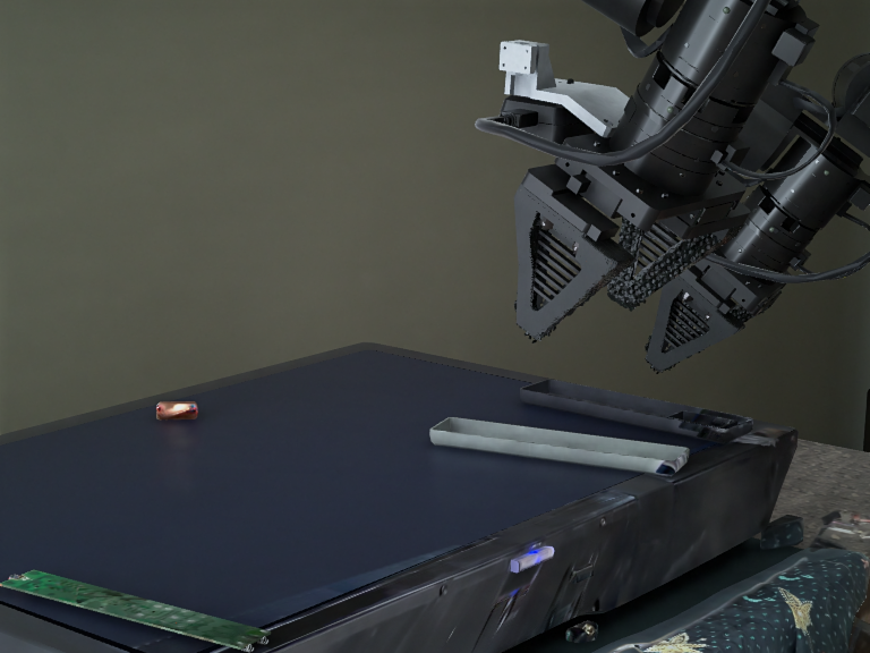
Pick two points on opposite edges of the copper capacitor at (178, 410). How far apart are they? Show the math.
Physical size ~ 3.3 cm
Edges: (156, 410), (196, 410)
Size in the image = 196 - 156 = 40 px
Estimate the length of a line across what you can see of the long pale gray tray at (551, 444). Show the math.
Physical size ~ 20.3 cm
Edges: (430, 429), (685, 462)
Size in the image = sqrt((685 - 430)**2 + (462 - 429)**2) = 257 px
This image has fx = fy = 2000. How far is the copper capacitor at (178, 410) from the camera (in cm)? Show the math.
Depth = focal length * physical size / size in the image = 2000 * 3.3 / 40 = 165.0 cm
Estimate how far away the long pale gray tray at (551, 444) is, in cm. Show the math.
Depth = focal length * physical size / size in the image = 2000 * 20.3 / 257 = 158.0 cm
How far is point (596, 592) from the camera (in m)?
1.46
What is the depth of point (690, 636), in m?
1.48
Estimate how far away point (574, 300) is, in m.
1.02
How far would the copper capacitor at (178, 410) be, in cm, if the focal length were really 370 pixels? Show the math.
Depth = focal length * physical size / size in the image = 370 * 3.3 / 40 = 30.5 cm
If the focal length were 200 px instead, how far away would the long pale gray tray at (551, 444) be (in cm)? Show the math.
Depth = focal length * physical size / size in the image = 200 * 20.3 / 257 = 15.8 cm
